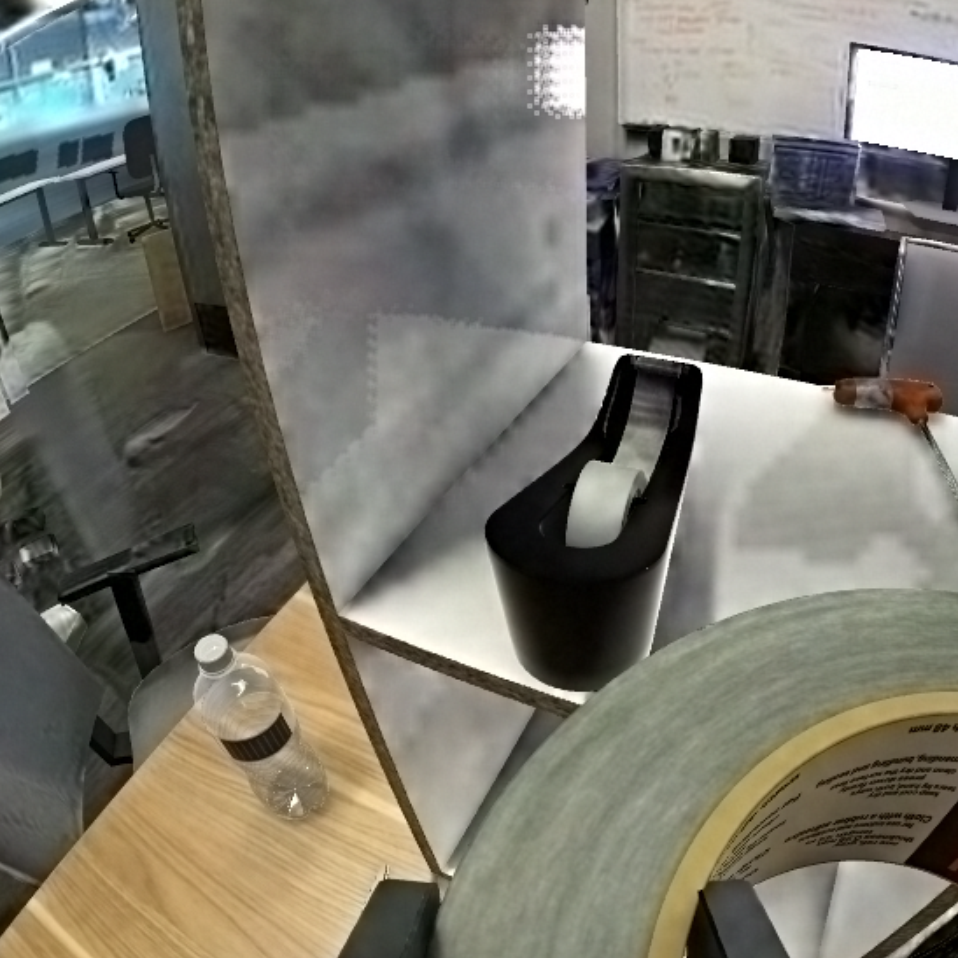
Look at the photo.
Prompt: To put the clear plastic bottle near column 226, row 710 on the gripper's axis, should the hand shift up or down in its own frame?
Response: down

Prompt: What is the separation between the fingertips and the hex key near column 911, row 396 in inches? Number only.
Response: 16.3

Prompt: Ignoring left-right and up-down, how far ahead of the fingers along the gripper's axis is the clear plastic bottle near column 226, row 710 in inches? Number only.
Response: 13.6

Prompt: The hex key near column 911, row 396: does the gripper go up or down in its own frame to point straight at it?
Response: up

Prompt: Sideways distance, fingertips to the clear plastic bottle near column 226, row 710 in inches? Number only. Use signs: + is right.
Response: -9.0

